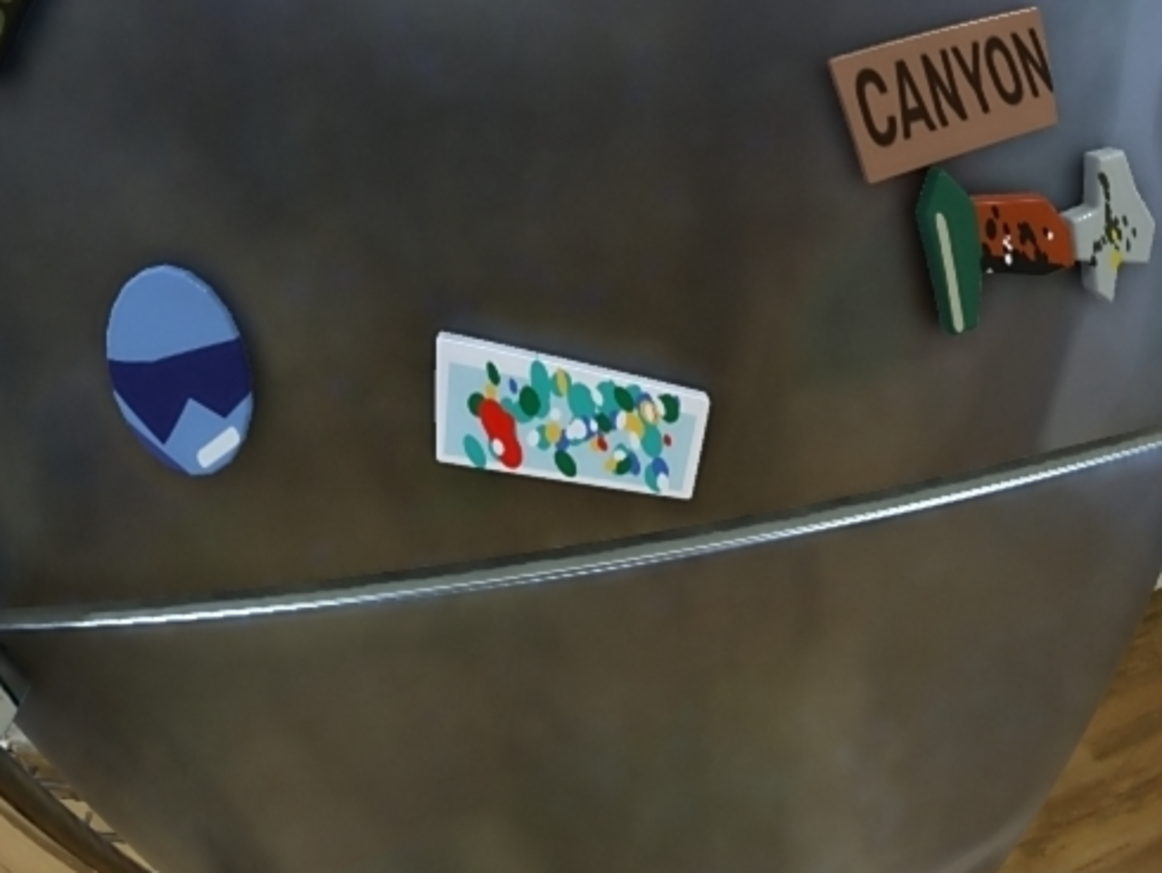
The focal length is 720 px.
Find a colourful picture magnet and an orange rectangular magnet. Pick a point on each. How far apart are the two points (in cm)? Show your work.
Colourful picture magnet: pixel (655, 447), depth: about 24.4 cm
Orange rectangular magnet: pixel (980, 81), depth: about 18.6 cm
Offset in the image plane: about 15.7 cm
Depth offset = 24.4 - 18.6 = 5.8 cm
Straight-line distance = sqrt(offset in the image plane^2 + depth offset^2) = sqrt(15.7^2 + 5.8^2) = 16.7 cm
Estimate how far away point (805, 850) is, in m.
0.42
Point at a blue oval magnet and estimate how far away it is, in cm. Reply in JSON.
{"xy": [174, 387], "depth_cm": 22.5}
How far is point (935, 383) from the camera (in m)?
0.24
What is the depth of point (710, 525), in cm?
28.8
